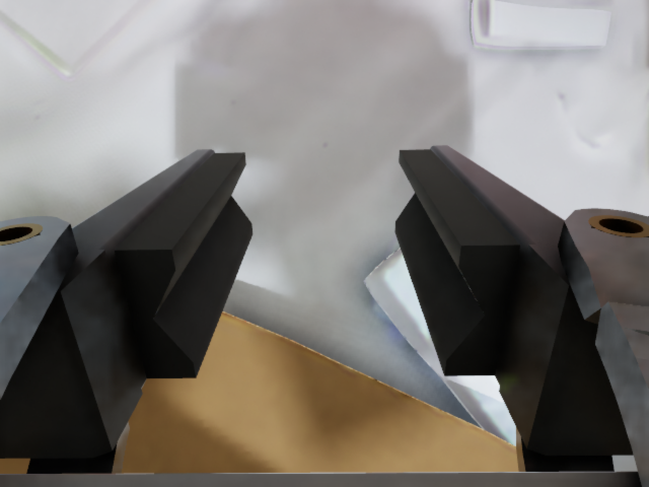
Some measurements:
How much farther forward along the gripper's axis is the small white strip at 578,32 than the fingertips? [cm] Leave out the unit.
9.3
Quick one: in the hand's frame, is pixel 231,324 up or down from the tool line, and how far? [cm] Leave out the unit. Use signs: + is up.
-5.4
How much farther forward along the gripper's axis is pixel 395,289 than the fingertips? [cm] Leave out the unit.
3.3
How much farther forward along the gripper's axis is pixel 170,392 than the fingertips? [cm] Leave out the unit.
0.7
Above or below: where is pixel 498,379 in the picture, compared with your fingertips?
below
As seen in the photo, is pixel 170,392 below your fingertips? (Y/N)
Y
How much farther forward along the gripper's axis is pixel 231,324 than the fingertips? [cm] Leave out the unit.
1.9
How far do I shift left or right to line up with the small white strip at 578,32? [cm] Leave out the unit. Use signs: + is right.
10.3
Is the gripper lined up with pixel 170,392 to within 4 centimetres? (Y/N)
N
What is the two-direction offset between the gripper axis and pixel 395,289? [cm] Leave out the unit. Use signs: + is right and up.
[2.6, -4.8]
